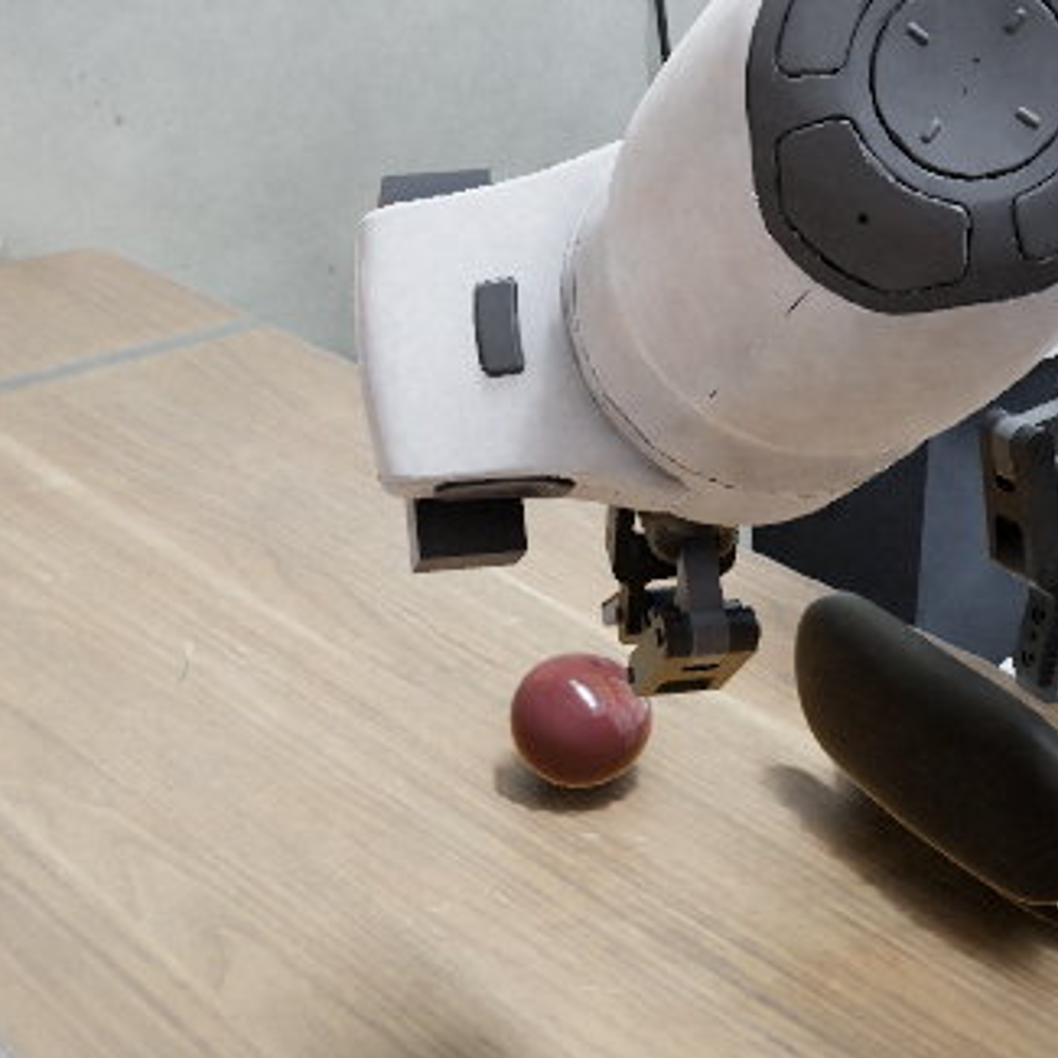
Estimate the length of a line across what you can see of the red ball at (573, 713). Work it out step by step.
Actual span: about 5.3 cm
Edge pixels: (534, 664), (621, 772)
Span in the image = sqrt((621 - 534)^2 + (772 - 664)^2) = 139 px
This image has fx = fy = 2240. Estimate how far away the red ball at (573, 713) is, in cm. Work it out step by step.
Depth = focal length * actual span / span in the image = 2240 * 5.3 / 139 = 85.4 cm
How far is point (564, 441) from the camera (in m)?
0.48
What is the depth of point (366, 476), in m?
1.17
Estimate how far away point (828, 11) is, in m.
0.35
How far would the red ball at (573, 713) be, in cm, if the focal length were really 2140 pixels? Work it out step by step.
Depth = focal length * actual span / span in the image = 2140 * 5.3 / 139 = 81.6 cm
